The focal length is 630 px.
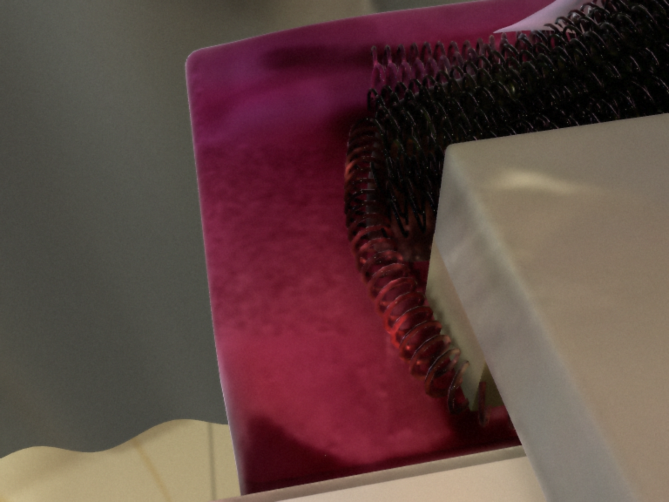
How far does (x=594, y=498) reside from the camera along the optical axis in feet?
0.363

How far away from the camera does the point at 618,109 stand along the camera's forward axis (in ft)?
0.702

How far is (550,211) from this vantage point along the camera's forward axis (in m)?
0.143

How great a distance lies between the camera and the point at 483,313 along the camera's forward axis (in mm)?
152

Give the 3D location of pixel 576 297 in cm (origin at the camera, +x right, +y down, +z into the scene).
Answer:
(4.8, 0.9, 12.5)

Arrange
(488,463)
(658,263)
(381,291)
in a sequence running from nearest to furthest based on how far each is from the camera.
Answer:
(658,263)
(488,463)
(381,291)

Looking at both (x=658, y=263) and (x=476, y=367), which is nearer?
(x=658, y=263)

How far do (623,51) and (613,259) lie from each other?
0.393 feet

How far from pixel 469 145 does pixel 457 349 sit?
5.6 cm

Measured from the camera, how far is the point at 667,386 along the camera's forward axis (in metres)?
0.111

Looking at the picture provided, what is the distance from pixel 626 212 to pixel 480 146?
0.038m

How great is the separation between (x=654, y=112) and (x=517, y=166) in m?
0.080

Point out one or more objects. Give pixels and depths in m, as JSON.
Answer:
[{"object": "loose spiral coil", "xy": [456, 383], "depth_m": 0.165}]

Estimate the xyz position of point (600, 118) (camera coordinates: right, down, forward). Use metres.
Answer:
(0.091, -0.045, 0.214)

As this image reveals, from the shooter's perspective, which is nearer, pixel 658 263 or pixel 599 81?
pixel 658 263

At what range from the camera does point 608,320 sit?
0.398 ft

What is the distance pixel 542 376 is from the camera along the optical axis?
12.4cm

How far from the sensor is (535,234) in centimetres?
13.8
